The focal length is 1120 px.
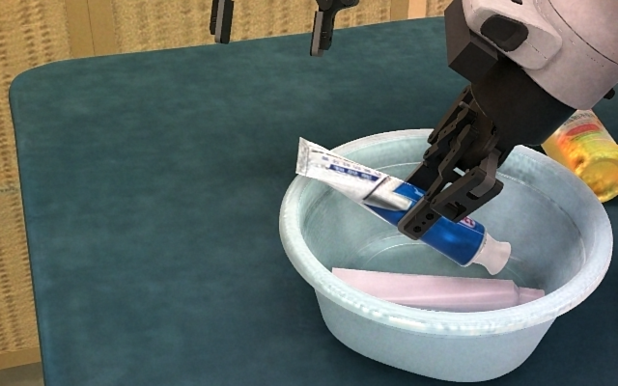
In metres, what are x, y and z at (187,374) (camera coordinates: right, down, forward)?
(-0.093, 0.140, 0.861)

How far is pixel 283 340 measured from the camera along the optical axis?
2.933ft

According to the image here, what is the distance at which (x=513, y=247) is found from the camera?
97.4 cm

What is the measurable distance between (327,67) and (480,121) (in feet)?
1.371

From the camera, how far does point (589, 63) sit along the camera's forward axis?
788 millimetres

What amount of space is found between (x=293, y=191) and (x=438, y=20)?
1.755 ft

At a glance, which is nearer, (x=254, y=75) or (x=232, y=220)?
(x=232, y=220)

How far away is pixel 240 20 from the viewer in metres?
1.709

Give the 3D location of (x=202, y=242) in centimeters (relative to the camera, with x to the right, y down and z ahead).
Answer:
(-9.5, 4.4, 99.7)

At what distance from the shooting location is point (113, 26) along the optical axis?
162.1cm

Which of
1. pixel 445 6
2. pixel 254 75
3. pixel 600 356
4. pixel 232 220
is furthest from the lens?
pixel 445 6

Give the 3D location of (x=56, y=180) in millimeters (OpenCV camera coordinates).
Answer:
(-243, -12, 1075)

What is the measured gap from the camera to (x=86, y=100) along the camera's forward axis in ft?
3.934

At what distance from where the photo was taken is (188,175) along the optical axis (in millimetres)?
1085

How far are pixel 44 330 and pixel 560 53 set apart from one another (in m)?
0.457

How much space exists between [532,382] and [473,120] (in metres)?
0.209

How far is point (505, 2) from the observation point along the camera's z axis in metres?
0.797

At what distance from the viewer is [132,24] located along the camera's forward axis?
64.28 inches

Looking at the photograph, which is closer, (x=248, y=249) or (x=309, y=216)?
(x=309, y=216)

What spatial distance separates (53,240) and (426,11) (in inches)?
39.53

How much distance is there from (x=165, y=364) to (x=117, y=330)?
5.8cm

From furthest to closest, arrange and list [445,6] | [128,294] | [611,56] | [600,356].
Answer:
[445,6], [128,294], [600,356], [611,56]

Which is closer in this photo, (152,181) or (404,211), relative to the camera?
(404,211)
